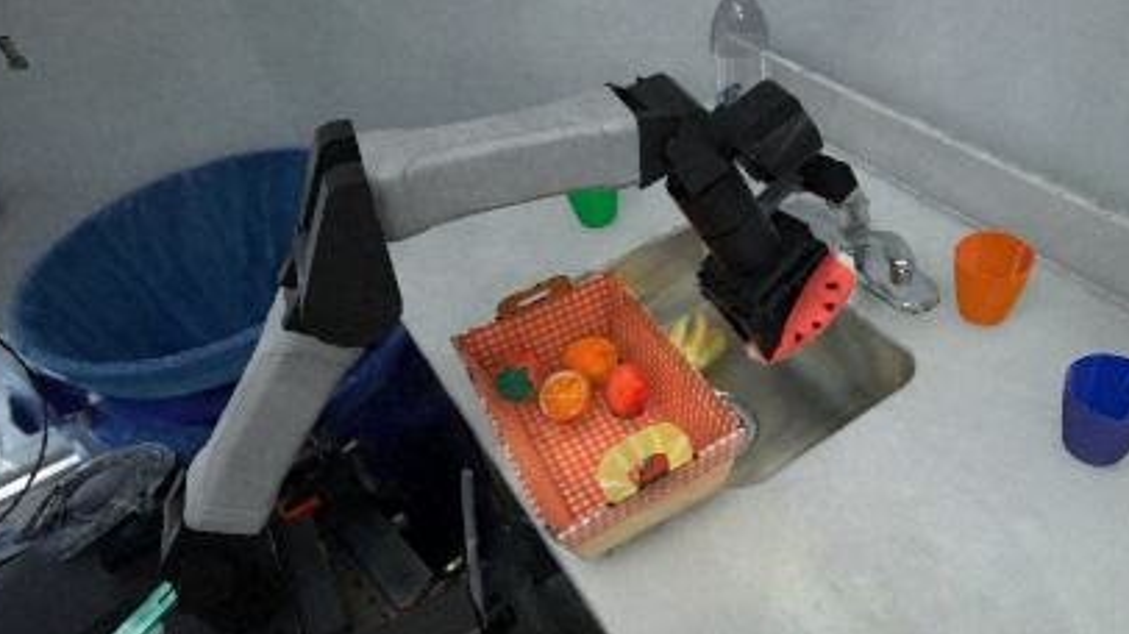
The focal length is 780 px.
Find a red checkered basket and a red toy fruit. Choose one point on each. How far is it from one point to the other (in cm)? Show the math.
Red checkered basket: pixel (582, 471), depth ~ 74.2 cm
Red toy fruit: pixel (621, 399), depth ~ 76.4 cm
Offset across the image ~ 7.5 cm
Depth offset = 76.4 - 74.2 = 2.2 cm
Straight-line distance = sqrt(offset across the image**2 + depth offset**2) = sqrt(7.5**2 + 2.2**2) = 7.8 cm
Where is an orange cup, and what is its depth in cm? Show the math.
Pixel: (1005, 257)
Edge pixels: (994, 230), (994, 324)
Size in pixels = 324 - 230 = 94 px
Physical size ~ 9.9 cm
Depth = focal length * physical size / size in pixels = 780 * 9.9 / 94 = 82.1 cm
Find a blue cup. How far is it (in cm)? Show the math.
Pixel: (1122, 396)
Edge pixels: (1115, 356), (1115, 463)
Size in pixels = 463 - 356 = 107 px
Physical size ~ 9.3 cm
Depth = focal length * physical size / size in pixels = 780 * 9.3 / 107 = 67.8 cm
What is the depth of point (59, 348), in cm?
112.6
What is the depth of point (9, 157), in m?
1.298
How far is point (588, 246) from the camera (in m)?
1.019
